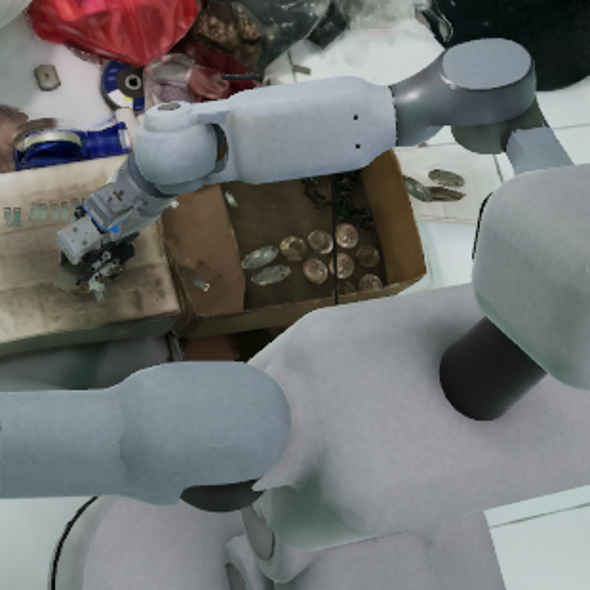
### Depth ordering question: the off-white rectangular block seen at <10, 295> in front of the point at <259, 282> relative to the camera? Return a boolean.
True

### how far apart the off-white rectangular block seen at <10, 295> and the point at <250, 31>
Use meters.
0.62

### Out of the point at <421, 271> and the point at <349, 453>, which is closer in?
point at <349, 453>

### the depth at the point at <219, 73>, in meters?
1.88

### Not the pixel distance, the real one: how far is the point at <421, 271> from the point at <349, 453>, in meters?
0.88

